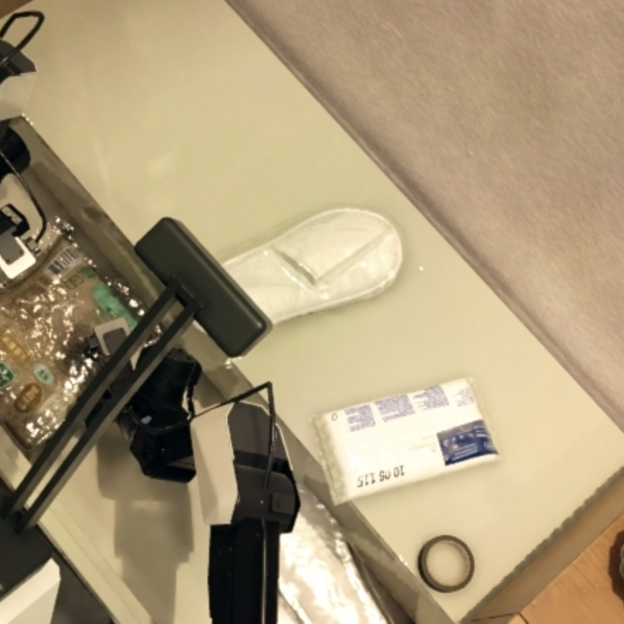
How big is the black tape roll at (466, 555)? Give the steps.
Actual span ≈ 6.2 cm
Opposite edges: (446, 535), (446, 592)
Apparent span = 592 − 535 = 57 px
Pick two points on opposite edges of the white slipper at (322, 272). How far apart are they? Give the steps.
Actual span ≈ 12.6 cm
Opposite edges: (300, 214), (336, 310)
Apparent span = √((336 − 300)² + (310 − 214)²) = 103 px
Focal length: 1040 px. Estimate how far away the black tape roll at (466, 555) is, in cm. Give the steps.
Depth = focal length × actual span ÷ apparent span = 1040 × 6.2 ÷ 57 = 113.1 cm
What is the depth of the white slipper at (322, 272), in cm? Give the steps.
Depth = focal length × actual span ÷ apparent span = 1040 × 12.6 ÷ 103 = 127.2 cm
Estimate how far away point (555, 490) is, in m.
1.23
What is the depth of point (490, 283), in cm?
134.2
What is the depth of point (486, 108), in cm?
113.3
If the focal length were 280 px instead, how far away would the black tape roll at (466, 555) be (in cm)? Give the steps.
Depth = focal length × actual span ÷ apparent span = 280 × 6.2 ÷ 57 = 30.5 cm
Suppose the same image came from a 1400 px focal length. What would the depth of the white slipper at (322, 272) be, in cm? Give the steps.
Depth = focal length × actual span ÷ apparent span = 1400 × 12.6 ÷ 103 = 171.3 cm
